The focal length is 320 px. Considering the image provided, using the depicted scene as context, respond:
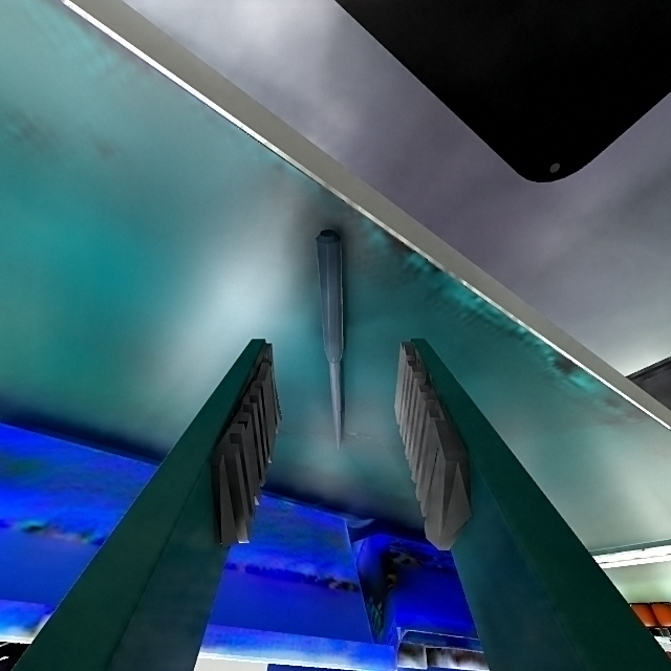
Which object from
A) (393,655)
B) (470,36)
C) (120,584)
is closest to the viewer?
(120,584)

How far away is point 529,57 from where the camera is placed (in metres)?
0.37

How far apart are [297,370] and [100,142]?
0.337 feet

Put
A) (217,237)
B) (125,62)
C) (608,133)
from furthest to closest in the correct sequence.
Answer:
1. (608,133)
2. (217,237)
3. (125,62)

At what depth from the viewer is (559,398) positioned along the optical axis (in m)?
0.15

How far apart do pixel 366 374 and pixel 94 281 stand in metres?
0.11

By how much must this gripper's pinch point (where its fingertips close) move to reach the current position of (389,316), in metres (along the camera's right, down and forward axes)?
(0.020, -0.020, 0.025)

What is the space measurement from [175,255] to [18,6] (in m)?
0.06

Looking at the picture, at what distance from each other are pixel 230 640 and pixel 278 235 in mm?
218

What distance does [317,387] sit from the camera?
0.15 meters

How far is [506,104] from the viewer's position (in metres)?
0.40

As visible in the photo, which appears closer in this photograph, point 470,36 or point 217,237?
point 217,237

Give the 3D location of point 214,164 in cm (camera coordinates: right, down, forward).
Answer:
(-3.3, -4.7, 8.7)

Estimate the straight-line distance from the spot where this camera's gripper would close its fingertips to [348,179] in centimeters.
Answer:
6.3

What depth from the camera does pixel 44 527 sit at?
0.18m

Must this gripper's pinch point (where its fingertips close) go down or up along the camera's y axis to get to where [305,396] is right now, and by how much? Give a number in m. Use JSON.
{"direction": "down", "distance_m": 0.019}

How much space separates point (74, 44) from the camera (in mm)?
71

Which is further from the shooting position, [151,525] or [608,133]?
[608,133]

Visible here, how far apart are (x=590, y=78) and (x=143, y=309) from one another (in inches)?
21.32

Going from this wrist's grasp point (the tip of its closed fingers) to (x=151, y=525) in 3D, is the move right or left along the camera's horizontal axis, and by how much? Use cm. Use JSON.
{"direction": "left", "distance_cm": 2.4}

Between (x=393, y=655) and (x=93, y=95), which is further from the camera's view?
(x=393, y=655)

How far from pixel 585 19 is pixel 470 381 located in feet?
1.52

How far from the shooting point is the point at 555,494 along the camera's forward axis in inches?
8.91

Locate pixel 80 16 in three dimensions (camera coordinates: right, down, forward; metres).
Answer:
(-0.055, -0.069, 0.068)

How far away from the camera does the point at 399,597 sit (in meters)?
0.26

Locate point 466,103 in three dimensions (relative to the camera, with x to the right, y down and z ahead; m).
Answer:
(0.165, -0.293, 0.401)

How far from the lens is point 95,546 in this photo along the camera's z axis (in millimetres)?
183
